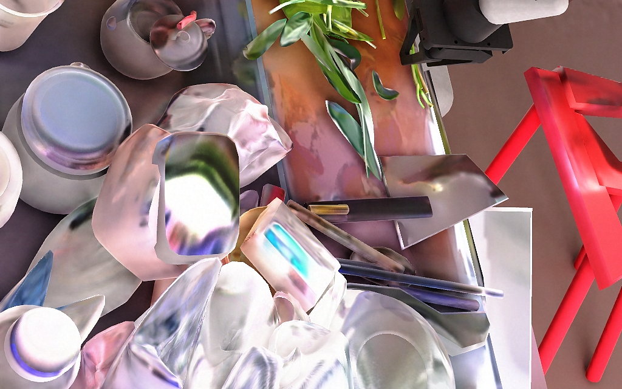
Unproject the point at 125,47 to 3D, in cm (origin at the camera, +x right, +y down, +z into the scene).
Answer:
(-16.8, -13.4, 113.1)

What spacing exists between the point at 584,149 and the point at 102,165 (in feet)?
3.309

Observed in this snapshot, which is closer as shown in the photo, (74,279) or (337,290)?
(74,279)

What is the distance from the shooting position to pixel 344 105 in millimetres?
1276

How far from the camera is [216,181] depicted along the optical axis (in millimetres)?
1034

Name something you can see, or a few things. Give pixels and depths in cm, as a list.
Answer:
- pale pink container (133, 219): 98.2 cm
- leftover stem (418, 84): 132.0 cm
- black case (389, 209): 124.1 cm

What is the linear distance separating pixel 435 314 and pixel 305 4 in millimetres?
344

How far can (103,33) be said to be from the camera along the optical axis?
3.756ft

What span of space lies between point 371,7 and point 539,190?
1.054m

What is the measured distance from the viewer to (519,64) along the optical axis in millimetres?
2405

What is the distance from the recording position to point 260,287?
1.059 meters

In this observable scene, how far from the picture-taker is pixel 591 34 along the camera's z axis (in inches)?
99.58

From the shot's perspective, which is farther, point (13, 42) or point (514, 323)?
point (514, 323)

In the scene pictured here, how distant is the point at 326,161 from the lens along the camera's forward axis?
1.241 m

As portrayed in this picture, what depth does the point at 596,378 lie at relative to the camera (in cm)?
219.2

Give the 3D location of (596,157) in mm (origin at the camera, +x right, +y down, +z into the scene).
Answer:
(426, -56, 1856)

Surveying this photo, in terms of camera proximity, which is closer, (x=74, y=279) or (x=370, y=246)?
(x=74, y=279)
